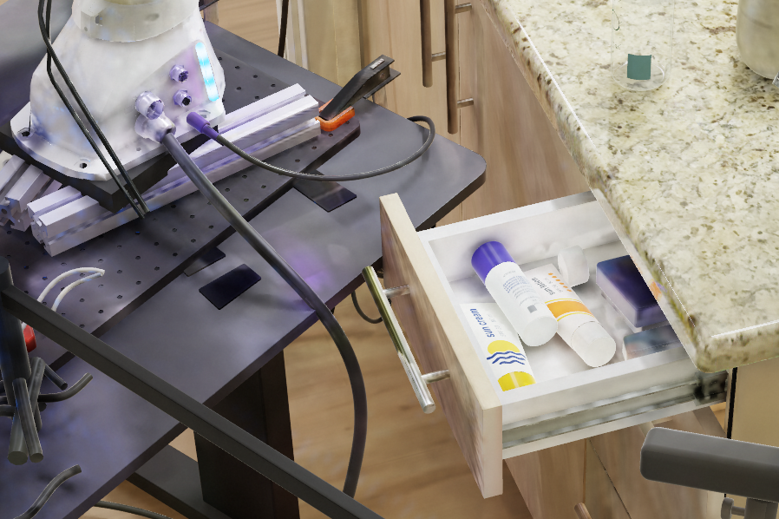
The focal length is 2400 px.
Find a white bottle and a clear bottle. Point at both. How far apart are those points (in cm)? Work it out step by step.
White bottle: at (537, 315), depth ≈ 220.6 cm
Clear bottle: at (652, 55), depth ≈ 225.4 cm
Difference across the image ≈ 27.1 cm
Depth difference = 225.4 - 220.6 = 4.8 cm
Straight-line distance = sqrt(difference across the image^2 + depth difference^2) = sqrt(27.1^2 + 4.8^2) = 27.5 cm
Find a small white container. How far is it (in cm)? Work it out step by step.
Pixel: (576, 272)
Edges: (567, 247), (579, 284)
Span in the image = sqrt((579 - 567)^2 + (284 - 247)^2) = 39 px
Actual span ≈ 3.7 cm
Depth = focal length * actual span / span in the image = 2400 * 3.7 / 39 = 227.7 cm
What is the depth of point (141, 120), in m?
2.303
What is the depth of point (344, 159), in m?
2.421
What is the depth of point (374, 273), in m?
2.242
